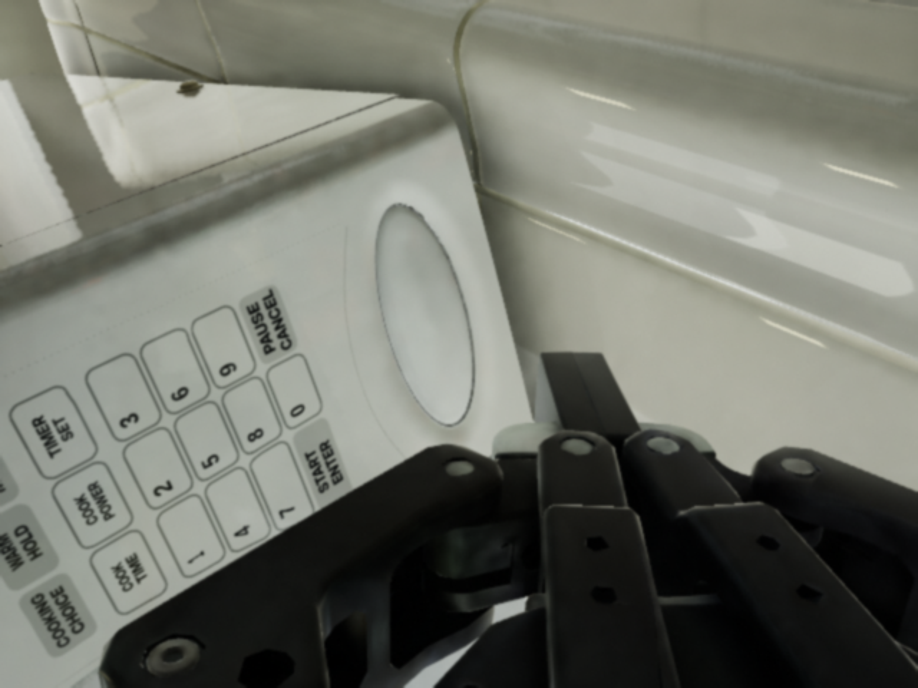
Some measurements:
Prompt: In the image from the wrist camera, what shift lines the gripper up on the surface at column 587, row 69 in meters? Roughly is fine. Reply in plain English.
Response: Before approaching the surface at column 587, row 69, the arm must first move 0.01 metres to the right and 0.06 metres up.

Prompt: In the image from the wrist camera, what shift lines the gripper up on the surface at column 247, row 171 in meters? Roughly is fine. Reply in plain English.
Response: Before approaching the surface at column 247, row 171, the arm must first move 0.07 metres to the left and 0.04 metres up.

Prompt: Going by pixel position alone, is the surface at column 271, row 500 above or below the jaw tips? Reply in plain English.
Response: In the photo, the surface at column 271, row 500 is below the jaw tips.

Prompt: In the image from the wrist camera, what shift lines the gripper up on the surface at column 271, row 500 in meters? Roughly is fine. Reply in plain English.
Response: Before approaching the surface at column 271, row 500, the arm must first move 0.07 metres to the left and 0.04 metres down.

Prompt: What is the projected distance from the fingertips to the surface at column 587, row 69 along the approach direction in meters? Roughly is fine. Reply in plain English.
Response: Depth-wise, along the approach, the surface at column 587, row 69 lies in front of the fingers by 0.05 metres.

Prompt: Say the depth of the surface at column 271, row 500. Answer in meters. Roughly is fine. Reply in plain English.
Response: From the viewpoint of this photo, the surface at column 271, row 500 is 0.20 metres away.

